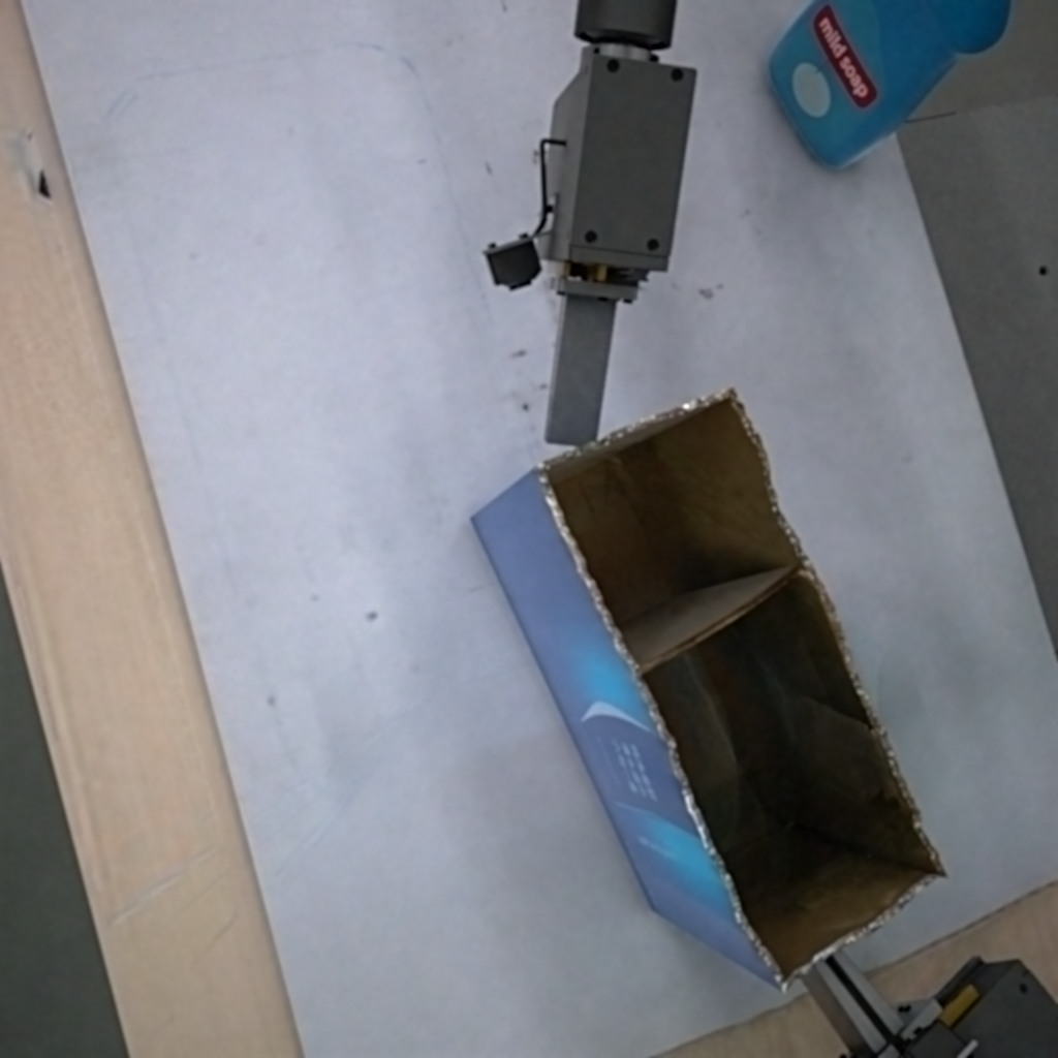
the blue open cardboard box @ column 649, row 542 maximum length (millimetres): 267
